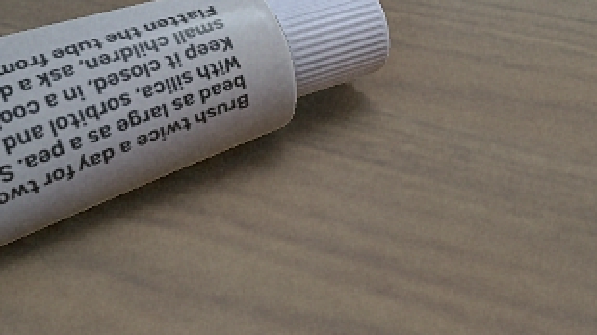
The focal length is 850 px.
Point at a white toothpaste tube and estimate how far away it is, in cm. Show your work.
Position in the image: (18, 99)
Endpoints: (48, 25), (120, 194)
Apparent size = sqrt((120 - 48)^2 + (194 - 25)^2) = 184 px
Actual size: about 2.6 cm
Depth = focal length * actual size / apparent size = 850 * 2.6 / 184 = 12.0 cm
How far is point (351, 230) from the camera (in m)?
0.122
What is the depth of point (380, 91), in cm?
15.2
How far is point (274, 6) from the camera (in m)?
0.132
